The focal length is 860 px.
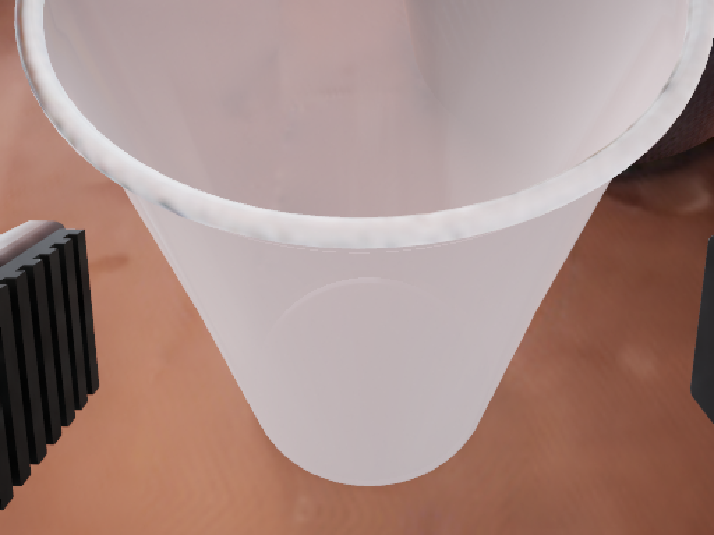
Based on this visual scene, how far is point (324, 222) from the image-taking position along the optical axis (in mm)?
76

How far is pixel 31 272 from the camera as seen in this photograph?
0.285ft

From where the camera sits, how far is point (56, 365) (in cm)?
9.4

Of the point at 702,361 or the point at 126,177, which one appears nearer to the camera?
the point at 126,177

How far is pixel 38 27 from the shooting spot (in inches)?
3.63

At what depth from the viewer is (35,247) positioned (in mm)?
93

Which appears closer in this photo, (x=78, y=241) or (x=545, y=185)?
(x=545, y=185)

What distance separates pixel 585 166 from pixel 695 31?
2.3cm

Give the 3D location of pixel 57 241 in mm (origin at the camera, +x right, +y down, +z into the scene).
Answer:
(-33, -3, 95)

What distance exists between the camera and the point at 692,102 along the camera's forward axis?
0.613 ft

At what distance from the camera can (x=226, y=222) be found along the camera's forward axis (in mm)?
77

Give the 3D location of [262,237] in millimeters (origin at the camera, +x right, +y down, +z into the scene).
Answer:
(-8, -3, 77)

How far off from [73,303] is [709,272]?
7.3cm

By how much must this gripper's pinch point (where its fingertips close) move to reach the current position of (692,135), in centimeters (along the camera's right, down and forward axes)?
(7.5, -3.3, 9.0)

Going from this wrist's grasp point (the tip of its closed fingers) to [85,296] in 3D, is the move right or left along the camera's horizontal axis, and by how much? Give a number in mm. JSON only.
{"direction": "left", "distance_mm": 37}

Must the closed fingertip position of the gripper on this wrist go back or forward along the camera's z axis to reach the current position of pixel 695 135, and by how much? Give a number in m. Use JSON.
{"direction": "forward", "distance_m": 0.091}

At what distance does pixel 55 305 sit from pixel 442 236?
4.4 cm

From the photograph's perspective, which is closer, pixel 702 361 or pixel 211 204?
pixel 211 204

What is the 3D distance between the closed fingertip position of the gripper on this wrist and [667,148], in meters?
0.119

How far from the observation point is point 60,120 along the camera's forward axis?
0.084 meters

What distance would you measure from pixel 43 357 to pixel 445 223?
0.146 feet

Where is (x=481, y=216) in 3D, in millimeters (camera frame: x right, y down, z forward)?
(11, -5, 76)

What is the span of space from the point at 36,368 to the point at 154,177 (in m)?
0.025

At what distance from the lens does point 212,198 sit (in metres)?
0.078
